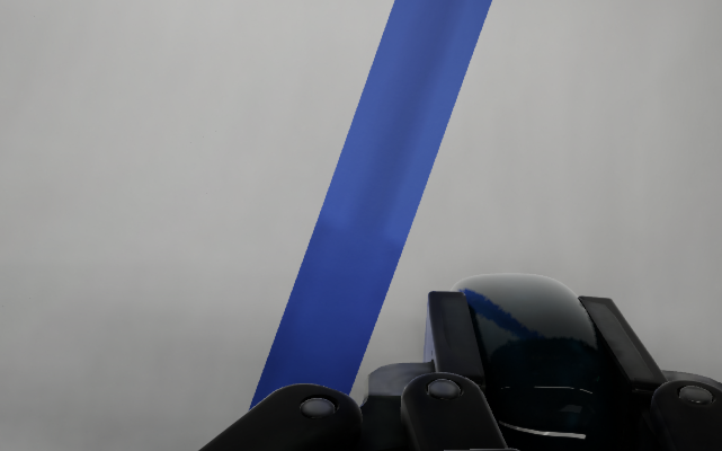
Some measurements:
Question: Looking at this photo, what's the depth of point [336, 378]? No need to be exact.
Answer: 23 cm

Question: Looking at this photo, what's the depth of point [531, 144]? No need to be exact.
Answer: 23 cm

Question: Looking at this photo, what's the depth of point [551, 81]? No need to be exact.
Answer: 22 cm

Question: Looking at this photo, what's the depth of point [587, 195]? No need to be exact.
Answer: 23 cm

Question: Looking at this photo, what's the depth of point [482, 341]? No need to be exact.
Answer: 15 cm

